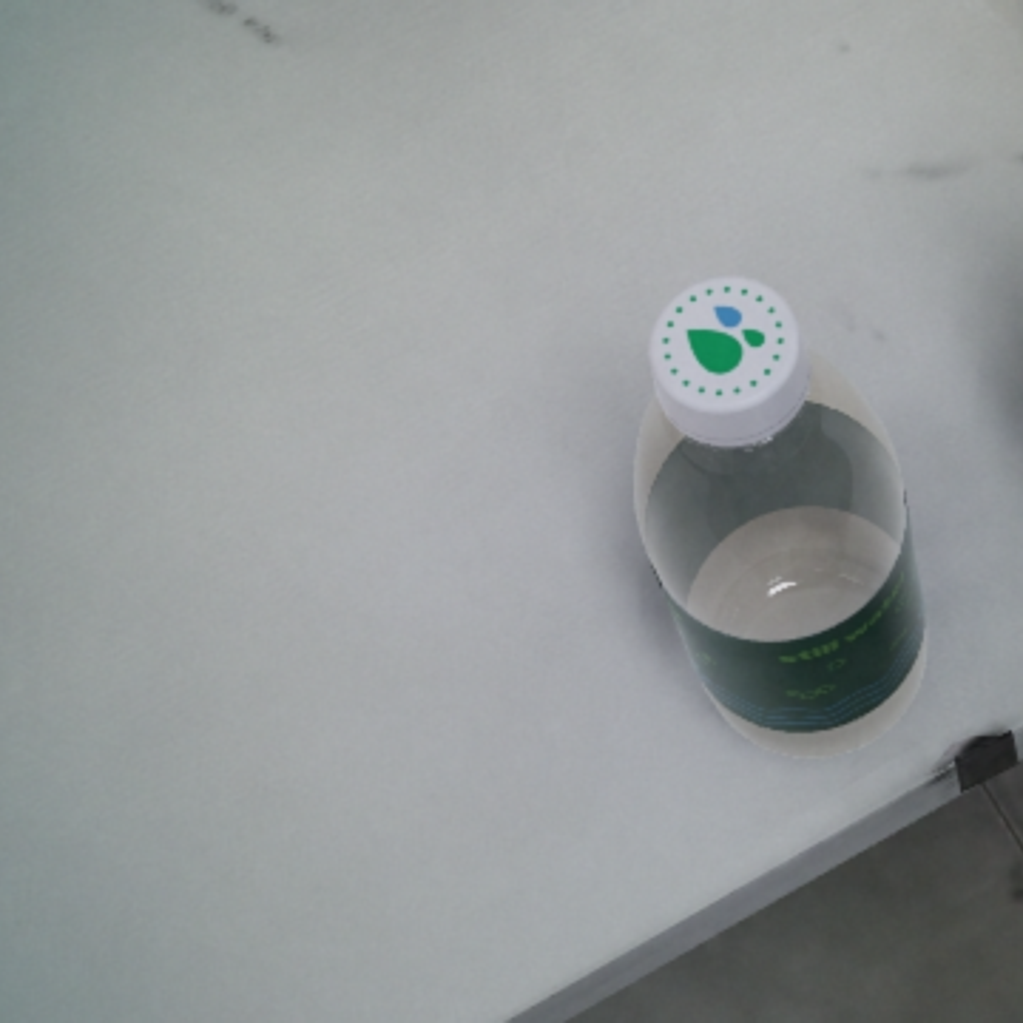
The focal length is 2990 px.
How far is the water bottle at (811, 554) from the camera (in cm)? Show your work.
Physical span: about 5.9 cm
Opposite edges: (665, 598), (912, 525)
Apparent span = sqrt((912 - 665)^2 + (598 - 525)^2) = 258 px
Distance = focal length * physical span / apparent span = 2990 * 5.9 / 258 = 68.4 cm
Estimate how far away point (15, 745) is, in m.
0.79
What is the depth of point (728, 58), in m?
0.85
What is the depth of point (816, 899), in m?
1.30
